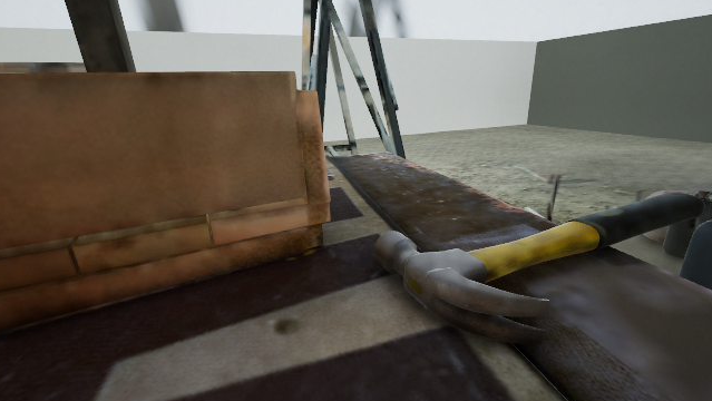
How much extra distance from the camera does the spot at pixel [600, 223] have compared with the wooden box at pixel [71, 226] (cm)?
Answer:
4 centimetres
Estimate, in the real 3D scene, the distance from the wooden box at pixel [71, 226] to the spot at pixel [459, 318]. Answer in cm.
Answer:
18 centimetres
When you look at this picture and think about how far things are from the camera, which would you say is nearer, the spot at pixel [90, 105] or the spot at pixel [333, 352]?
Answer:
the spot at pixel [333, 352]
